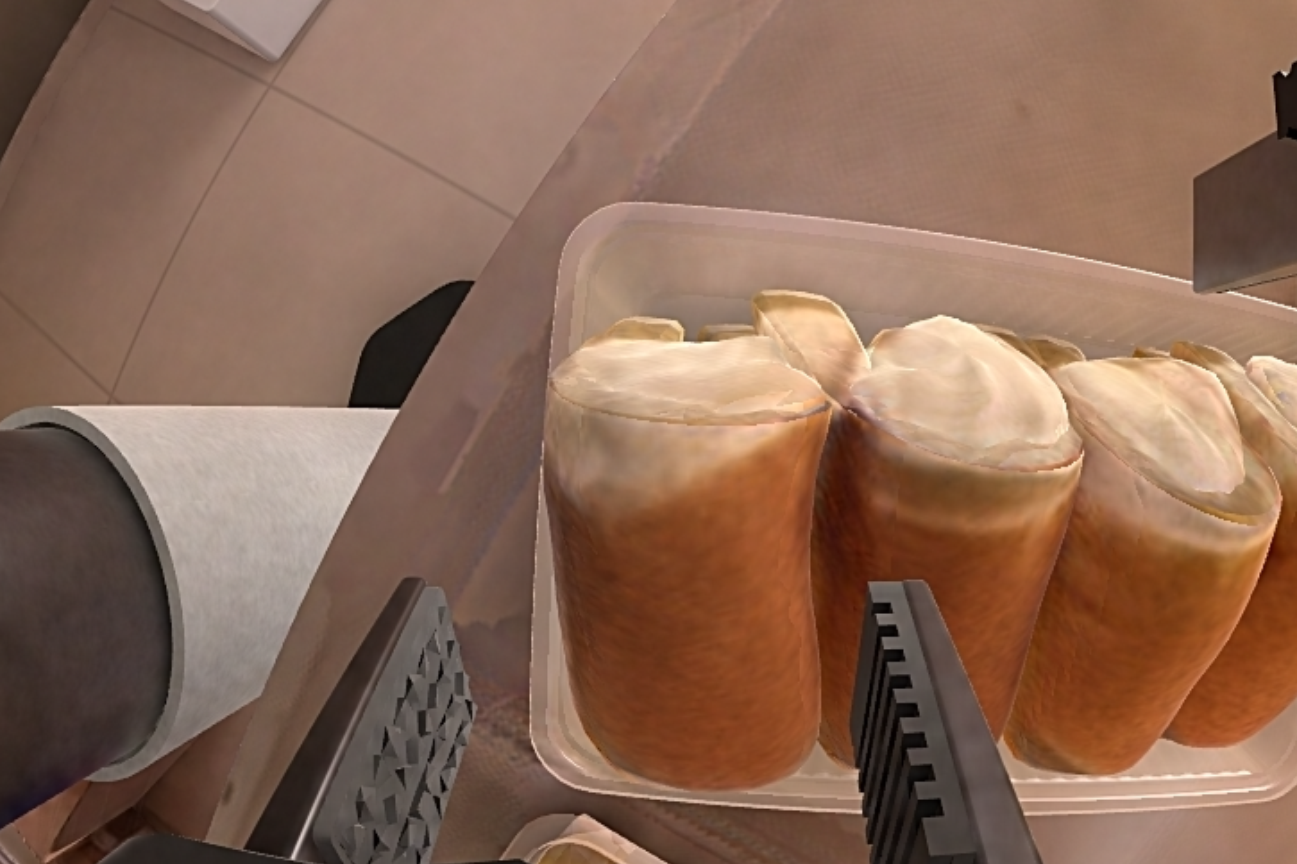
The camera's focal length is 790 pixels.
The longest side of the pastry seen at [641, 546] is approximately 9.3 centimetres.
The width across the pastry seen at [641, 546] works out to 4.8 centimetres.
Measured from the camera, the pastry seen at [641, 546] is 12.8 centimetres away.
